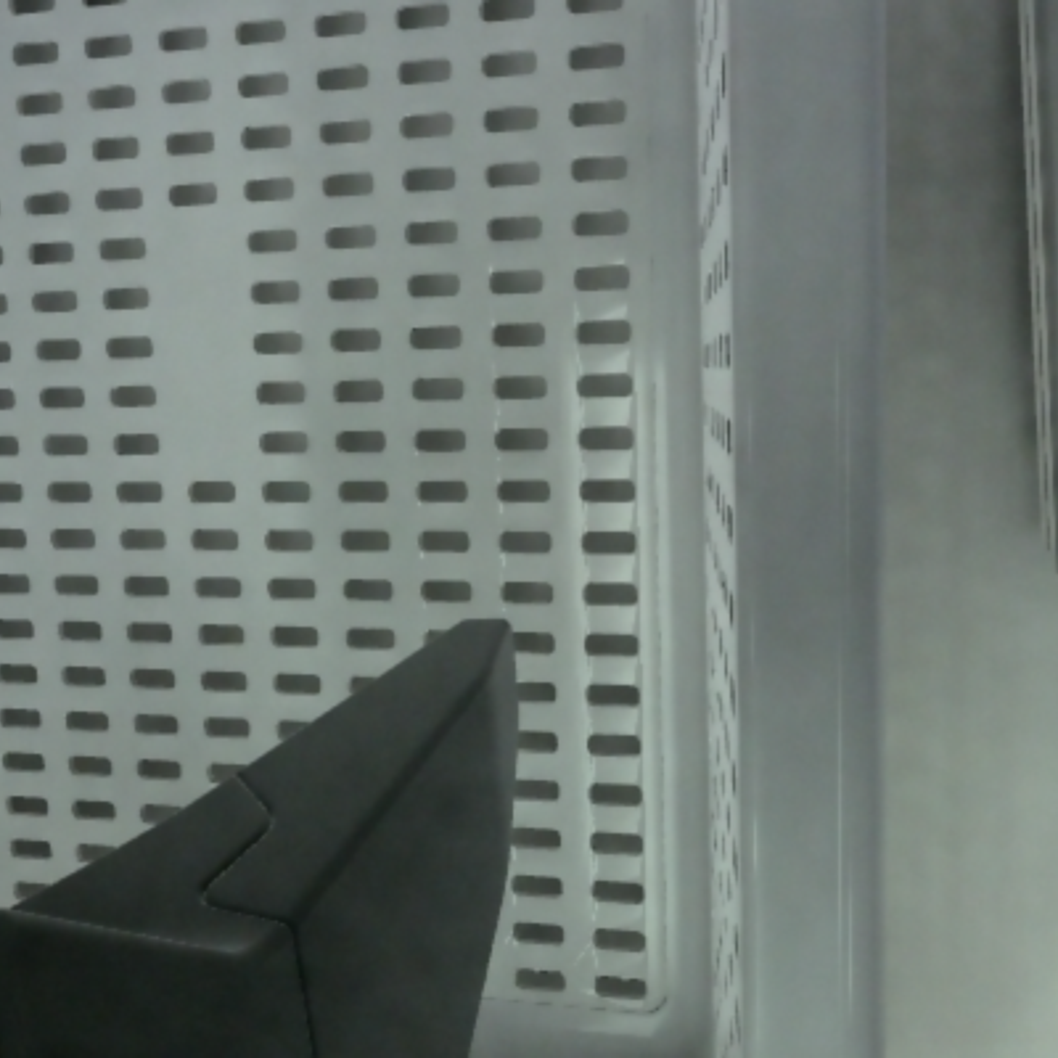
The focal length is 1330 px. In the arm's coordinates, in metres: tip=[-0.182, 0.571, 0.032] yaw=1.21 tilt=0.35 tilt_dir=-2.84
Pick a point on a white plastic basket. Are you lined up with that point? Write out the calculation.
White plastic basket: at (797, 128)
Spot straight below the gripper: (818, 621)
Error right in the picture ≈ -0.001 m
Error up in the picture ≈ 0.048 m
Picture right, in the arm's axes = (cos(yaw), sin(yaw)) = (cos(1.21), sin(1.21)) = (0.353, 0.936)
Picture up, in the arm's axes = (-sin(yaw), cos(yaw)) = (-0.936, 0.353)
Move = error right × picture right + error up × picture up = -0.001 × (0.353, 0.936) + 0.048 × (-0.936, 0.353) = (-0.045, 0.016) m
New position = tip + move = (-0.182, 0.571) + (-0.045, 0.016) = (-0.227, 0.587) m
Distance to move = √((-0.045)² + 0.016²) = 0.048 m
Lined up (within 0.02 m)? 0.048 ≥ 0.02, so no
